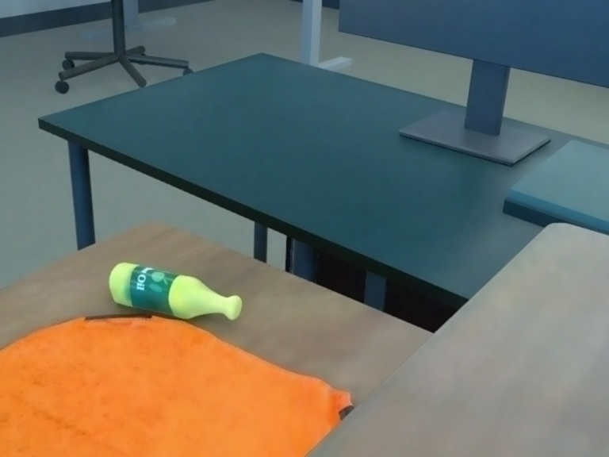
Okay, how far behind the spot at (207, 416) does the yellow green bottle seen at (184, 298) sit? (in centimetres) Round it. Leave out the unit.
9
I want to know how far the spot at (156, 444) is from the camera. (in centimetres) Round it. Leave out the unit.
49
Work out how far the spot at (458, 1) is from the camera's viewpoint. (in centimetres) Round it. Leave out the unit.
121
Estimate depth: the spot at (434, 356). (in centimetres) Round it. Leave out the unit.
37
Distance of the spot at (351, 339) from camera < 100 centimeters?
yes
